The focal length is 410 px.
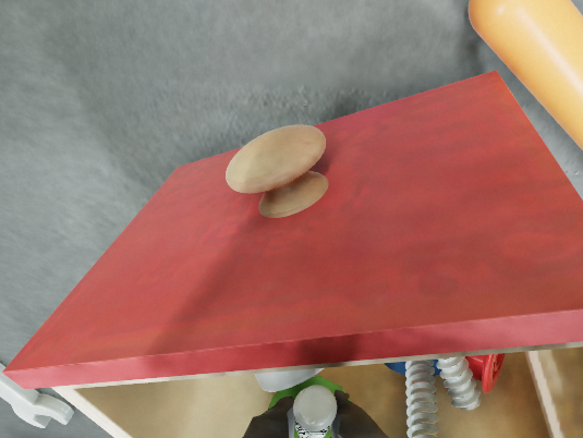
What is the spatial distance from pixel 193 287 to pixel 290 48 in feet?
0.288

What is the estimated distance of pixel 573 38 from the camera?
10.2 centimetres

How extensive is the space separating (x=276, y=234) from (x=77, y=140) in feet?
0.409

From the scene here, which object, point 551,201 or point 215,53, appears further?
point 215,53

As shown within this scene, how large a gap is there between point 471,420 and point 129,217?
0.171m

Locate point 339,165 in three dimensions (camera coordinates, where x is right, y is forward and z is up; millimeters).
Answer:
(12, 105, 14)

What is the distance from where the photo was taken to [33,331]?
27.5cm

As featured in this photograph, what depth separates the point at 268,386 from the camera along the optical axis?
0.487 feet

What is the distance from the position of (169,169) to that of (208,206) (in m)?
0.067

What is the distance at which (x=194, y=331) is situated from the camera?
7.3cm

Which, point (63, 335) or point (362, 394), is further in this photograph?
point (362, 394)

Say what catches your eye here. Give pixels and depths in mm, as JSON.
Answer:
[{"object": "toy screw", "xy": [417, 369], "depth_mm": 161}]

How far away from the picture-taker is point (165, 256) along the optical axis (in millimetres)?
101

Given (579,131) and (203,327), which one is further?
(579,131)

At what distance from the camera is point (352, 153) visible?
0.108 metres

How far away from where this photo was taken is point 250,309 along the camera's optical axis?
0.072 metres

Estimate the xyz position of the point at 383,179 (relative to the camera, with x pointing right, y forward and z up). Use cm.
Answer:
(2.0, 9.1, 0.9)

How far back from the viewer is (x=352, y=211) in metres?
0.085
